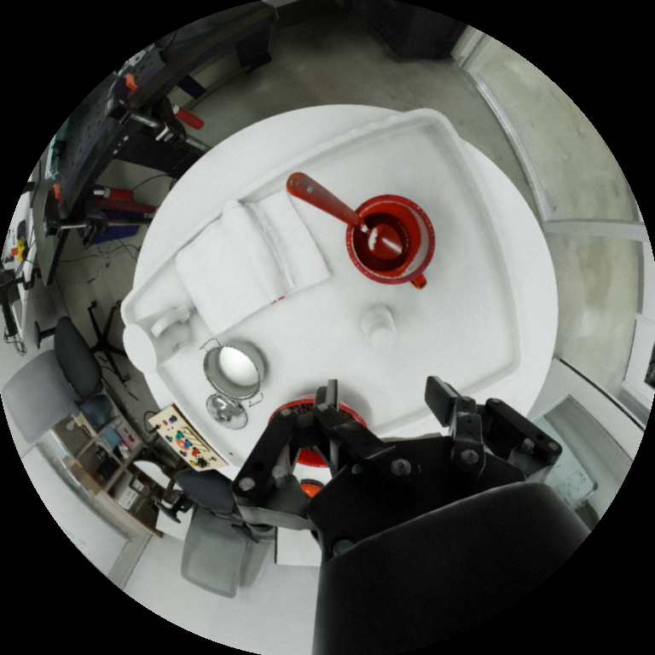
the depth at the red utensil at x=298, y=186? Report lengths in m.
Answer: It's roughly 0.13 metres from the lens.
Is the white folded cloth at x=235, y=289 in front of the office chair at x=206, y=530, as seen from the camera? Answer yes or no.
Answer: yes
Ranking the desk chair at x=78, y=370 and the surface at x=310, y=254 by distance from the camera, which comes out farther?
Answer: The desk chair at x=78, y=370 is deeper.
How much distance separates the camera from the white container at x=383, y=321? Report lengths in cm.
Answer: I'd estimate 26 centimetres.
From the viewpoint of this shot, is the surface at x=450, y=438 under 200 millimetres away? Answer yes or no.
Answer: yes
